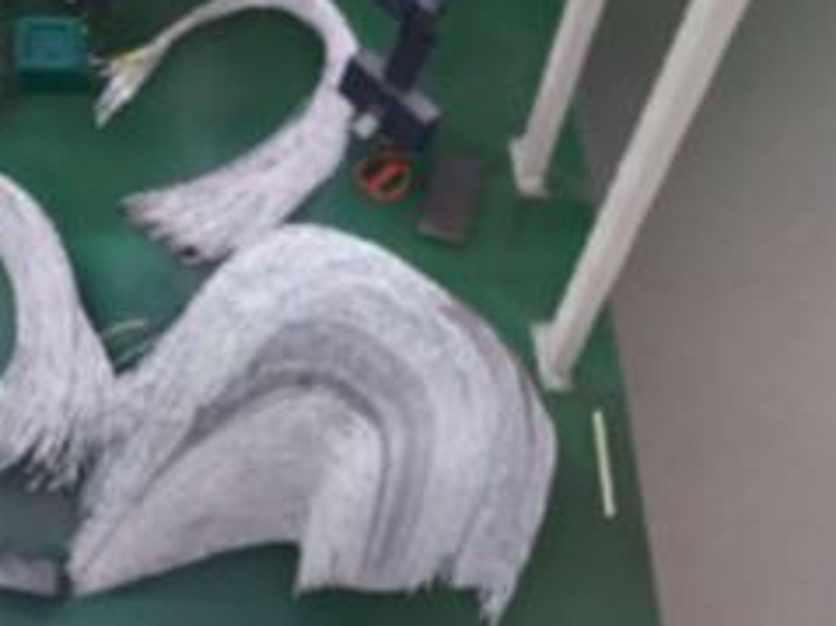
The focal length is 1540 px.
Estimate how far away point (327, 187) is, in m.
2.367
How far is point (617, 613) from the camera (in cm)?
203.5
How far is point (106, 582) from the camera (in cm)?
202.4
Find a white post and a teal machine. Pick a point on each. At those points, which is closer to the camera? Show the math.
White post: at (564, 71), depth ≈ 213.5 cm
Teal machine: at (54, 50), depth ≈ 242.2 cm
Compare the depths: 213.5 < 242.2
Answer: white post
